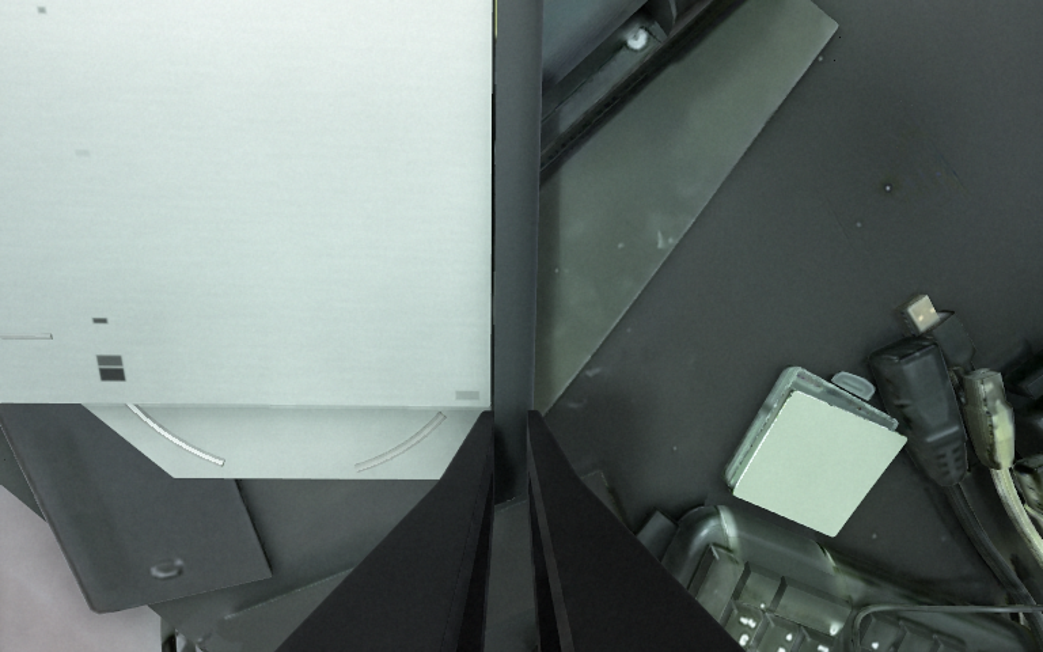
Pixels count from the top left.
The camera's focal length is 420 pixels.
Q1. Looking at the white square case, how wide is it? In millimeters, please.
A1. 60 mm

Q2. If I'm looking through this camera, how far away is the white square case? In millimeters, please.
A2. 185 mm

